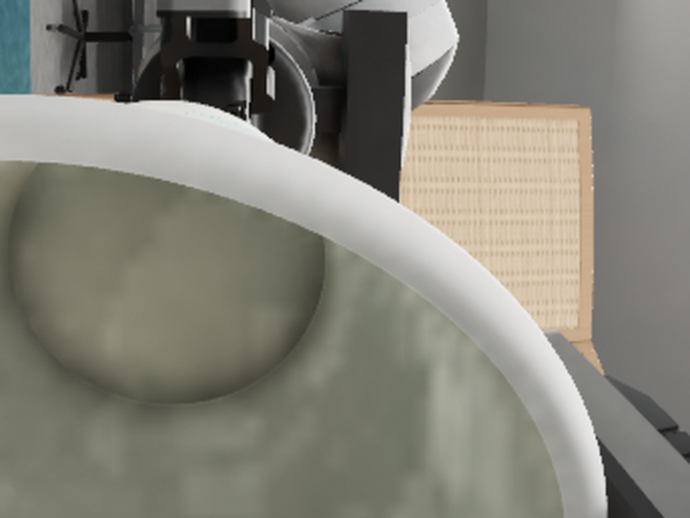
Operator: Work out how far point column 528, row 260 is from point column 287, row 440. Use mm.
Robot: 1452 mm
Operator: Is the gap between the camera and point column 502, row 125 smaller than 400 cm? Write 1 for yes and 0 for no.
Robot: 1
